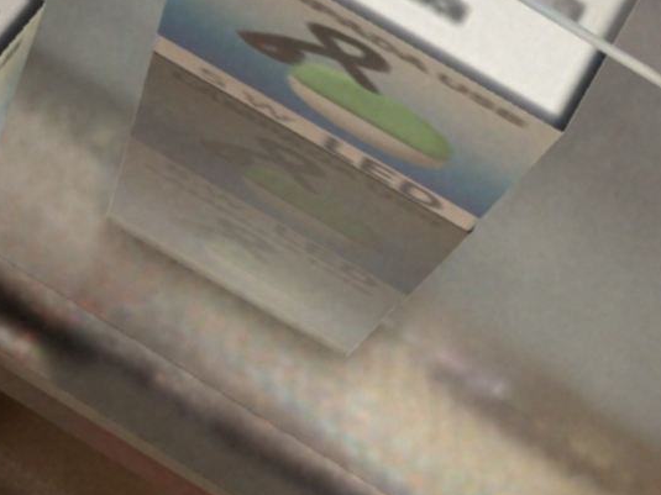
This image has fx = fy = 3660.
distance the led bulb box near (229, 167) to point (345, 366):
13.8cm
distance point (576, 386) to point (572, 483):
2.1cm
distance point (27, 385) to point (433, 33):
33.8cm
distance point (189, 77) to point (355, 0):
9.9cm
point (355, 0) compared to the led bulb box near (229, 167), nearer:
Point (355, 0)
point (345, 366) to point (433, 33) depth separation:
27.8cm
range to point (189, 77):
59.6cm
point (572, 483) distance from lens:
78.1cm
